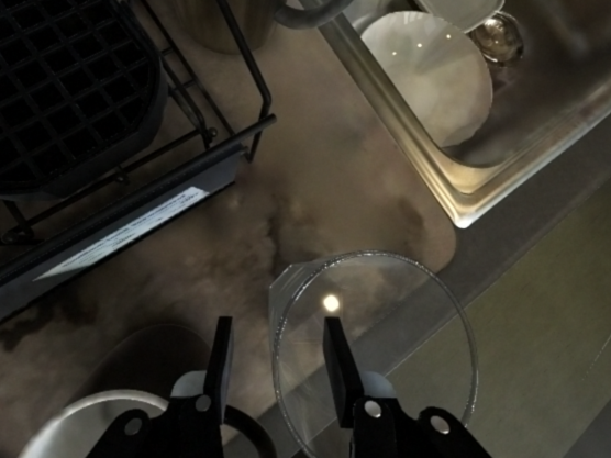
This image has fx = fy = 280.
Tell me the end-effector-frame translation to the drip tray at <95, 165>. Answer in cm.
It's 8.4 centimeters left, 7.9 centimeters up and 1.5 centimeters forward.

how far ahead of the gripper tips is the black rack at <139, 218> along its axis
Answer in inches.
The black rack at <139, 218>: 1.1 inches.

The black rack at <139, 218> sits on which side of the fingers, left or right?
Left, judging by the image.

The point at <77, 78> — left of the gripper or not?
yes

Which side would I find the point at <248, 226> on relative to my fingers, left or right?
That's left.

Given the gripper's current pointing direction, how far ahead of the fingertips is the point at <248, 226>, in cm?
Roughly 10.5 centimeters ahead of the tips.

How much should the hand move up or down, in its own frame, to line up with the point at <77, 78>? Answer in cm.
The up/down offset of the point at <77, 78> from the tool axis, in the gripper's own frame, is 11.7 centimeters up.

